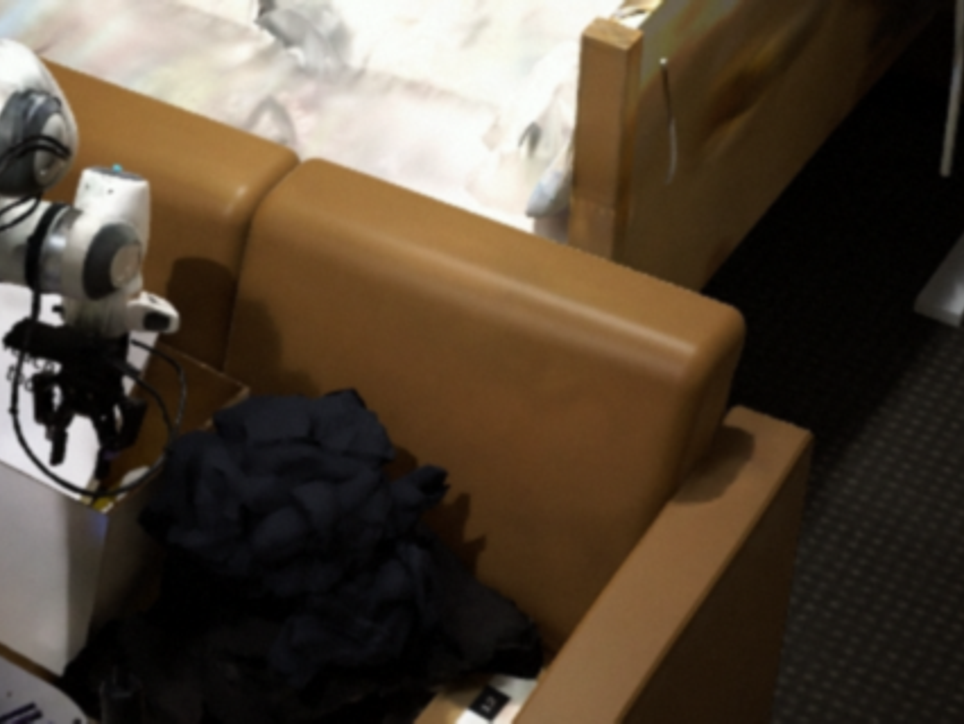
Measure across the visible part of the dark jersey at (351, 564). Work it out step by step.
Real size ≈ 35.9 cm
Edges: (215, 432), (441, 651)
Size in the image = √((441 − 215)² + (651 − 432)²) = 315 px
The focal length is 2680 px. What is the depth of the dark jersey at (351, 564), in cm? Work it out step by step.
Depth = focal length × real size ÷ size in the image = 2680 × 35.9 ÷ 315 = 305.4 cm
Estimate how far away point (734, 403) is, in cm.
421.2
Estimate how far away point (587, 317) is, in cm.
302.8
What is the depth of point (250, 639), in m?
3.015
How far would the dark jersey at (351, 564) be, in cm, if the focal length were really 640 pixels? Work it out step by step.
Depth = focal length × real size ÷ size in the image = 640 × 35.9 ÷ 315 = 72.9 cm
